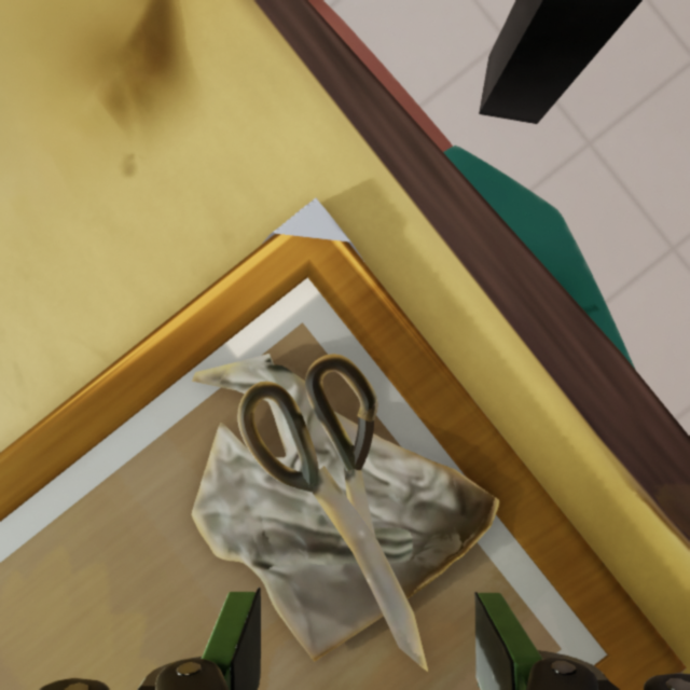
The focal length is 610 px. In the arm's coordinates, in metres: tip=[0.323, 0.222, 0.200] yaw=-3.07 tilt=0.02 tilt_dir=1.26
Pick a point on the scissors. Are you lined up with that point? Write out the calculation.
Scissors: at (352, 515)
Where the gripper would land: (357, 479)
Offset right in the image ~ -0.003 m
Offset up in the image ~ -0.019 m
Image right, in the arm's axes = (cos(yaw), sin(yaw)) = (cos(-3.07), sin(-3.07)) = (-0.997, -0.072)
Image up, in the arm's axes = (-sin(yaw), cos(yaw)) = (0.072, -0.997)
Move = offset right * image right + offset up * image up = -0.003 * (-0.997, -0.072) + (-0.019) * (0.072, -0.997) = (0.002, 0.019) m
Target = tip + move = (0.323, 0.222) + (0.002, 0.019) = (0.325, 0.241) m
Distance to move = sqrt(0.002**2 + 0.019**2) = 0.019 m
Lined up (within 0.02 m)? 0.019 < 0.02, so yes
